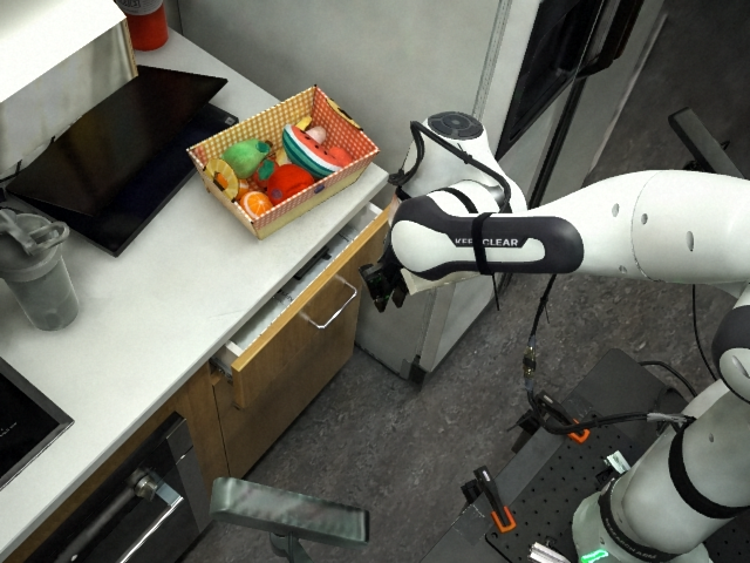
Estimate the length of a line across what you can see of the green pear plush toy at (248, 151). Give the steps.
Real size ≈ 5.0 cm
Edge pixels: (239, 141), (258, 164)
Size in pixels = √((258 - 239)² + (164 - 141)²) = 30 px
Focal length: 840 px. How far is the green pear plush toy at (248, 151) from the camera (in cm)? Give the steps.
Distance from the camera = focal length · real size / size in pixels = 840 · 5.0 / 30 = 140.0 cm
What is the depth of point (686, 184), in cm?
77.5
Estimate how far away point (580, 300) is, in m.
2.465
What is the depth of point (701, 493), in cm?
93.0
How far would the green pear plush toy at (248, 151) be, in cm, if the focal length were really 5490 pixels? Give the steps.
Distance from the camera = focal length · real size / size in pixels = 5490 · 5.0 / 30 = 915.0 cm
